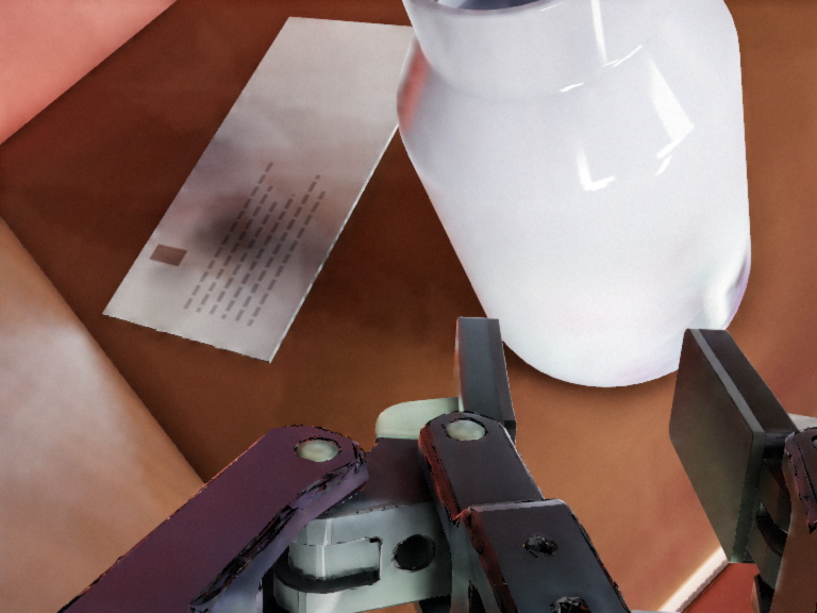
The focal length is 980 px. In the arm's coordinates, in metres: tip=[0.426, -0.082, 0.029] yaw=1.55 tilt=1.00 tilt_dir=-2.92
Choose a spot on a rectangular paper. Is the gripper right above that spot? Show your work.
Rectangular paper: at (260, 180)
Spot straight below the gripper: (659, 585)
Error right in the image ≈ -0.144 m
Error up in the image ≈ 0.176 m
Image right, in the arm's axes = (cos(yaw), sin(yaw)) = (cos(1.55), sin(1.55)) = (0.021, 1.000)
Image up, in the arm's axes = (-sin(yaw), cos(yaw)) = (-1.000, 0.021)
Move = error right × image right + error up × image up = -0.144 × (0.021, 1.000) + 0.176 × (-1.000, 0.021) = (-0.179, -0.140) m
New position = tip + move = (0.426, -0.082) + (-0.179, -0.140) = (0.247, -0.222) m
Length of the move = √((-0.179)² + (-0.140)²) = 0.227 m
Lined up (within 0.02 m)? 0.227 ≥ 0.02, so no
